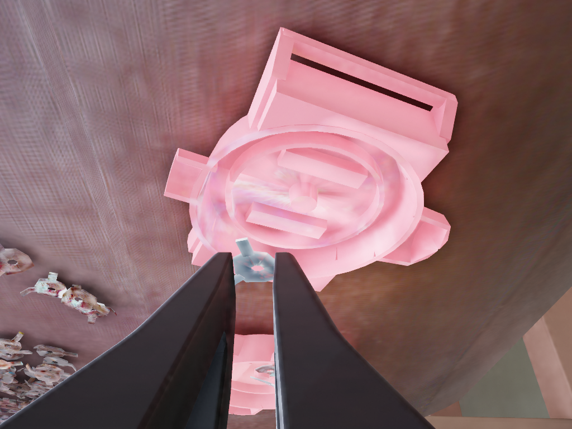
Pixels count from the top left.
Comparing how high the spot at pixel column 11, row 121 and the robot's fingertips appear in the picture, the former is higher.
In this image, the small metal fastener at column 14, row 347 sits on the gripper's left.
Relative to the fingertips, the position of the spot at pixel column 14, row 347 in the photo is lower.
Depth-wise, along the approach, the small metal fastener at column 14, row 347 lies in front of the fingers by 42 mm.
